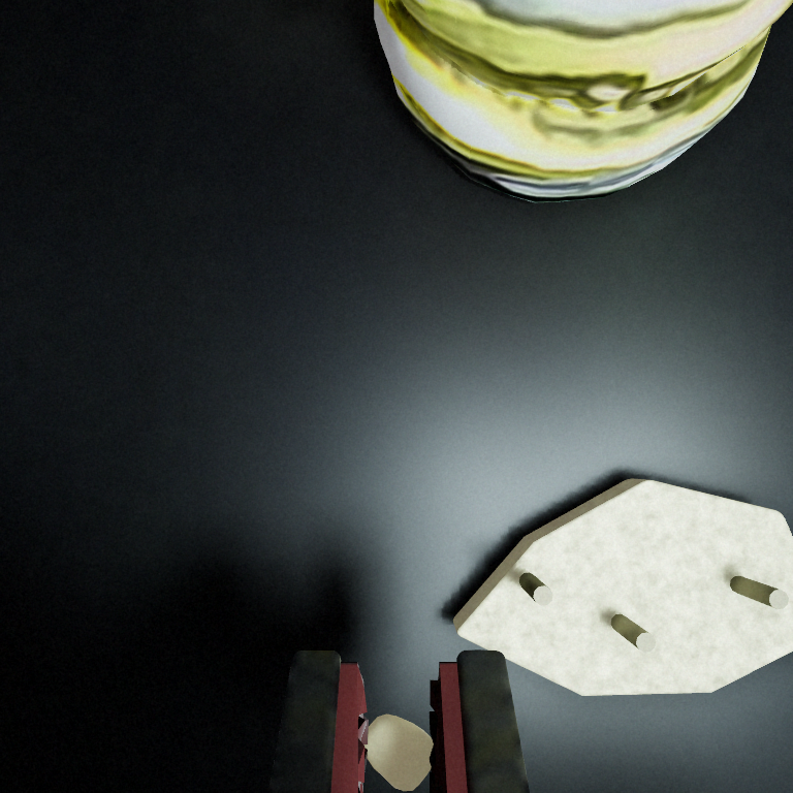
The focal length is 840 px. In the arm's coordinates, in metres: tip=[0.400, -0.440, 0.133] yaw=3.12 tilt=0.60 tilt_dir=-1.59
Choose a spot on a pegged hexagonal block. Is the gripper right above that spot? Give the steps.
Pegged hexagonal block: at (662, 582)
Spot straight below the gripper: (398, 620)
Error right in the picture ≈ 0.045 m
Error up in the picture ≈ 0.008 m
Picture right, in the arm's axes = (cos(yaw), sin(yaw)) = (cos(3.12), sin(3.12)) = (-1.000, 0.022)
Picture up, in the arm's axes = (-sin(yaw), cos(yaw)) = (-0.022, -1.000)
Move = error right × picture right + error up × picture up = 0.045 × (-1.000, 0.022) + 0.008 × (-0.022, -1.000) = (-0.045, -0.007) m
Target = tip + move = (0.400, -0.440) + (-0.045, -0.007) = (0.355, -0.447) m
Distance to move = √((-0.045)² + (-0.007)²) = 0.046 m
Lined up (within 0.02 m)? 0.046 ≥ 0.02, so no
